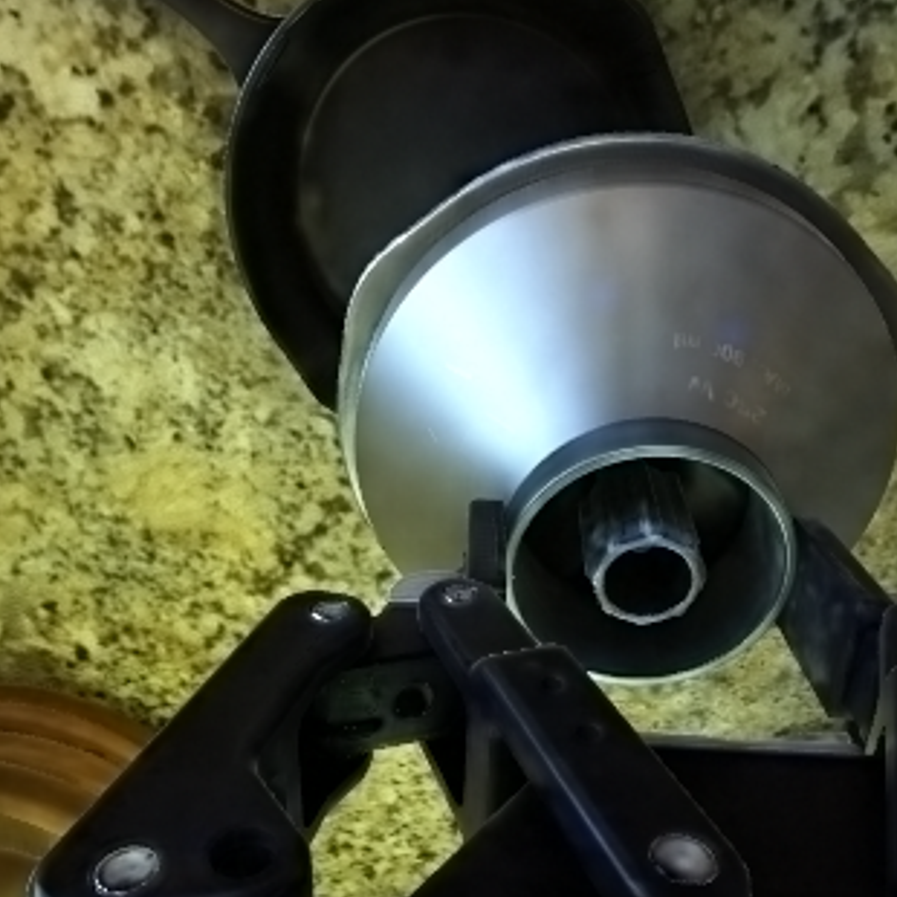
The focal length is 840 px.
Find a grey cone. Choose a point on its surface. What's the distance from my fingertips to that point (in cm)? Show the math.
Where the fingertips would meet: at (637, 543), depth ~ 17.2 cm
Grey cone: at (643, 334), depth ~ 15.8 cm
Ahead = object depth - fingertip depth = 15.8 - 17.2 = -1.4 cm
Right of the fingertips ~ -0.1 cm
Down from the fingertips ~ -4.0 cm
Total distance = sqrt(ahead**2 + right**2 + down**2) = sqrt((-1.4)**2 + (-0.1)**2 + (-4.0)**2) = 4.2 cm
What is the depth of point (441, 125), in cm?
28.9
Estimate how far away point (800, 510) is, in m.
0.17
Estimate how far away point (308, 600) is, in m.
0.12
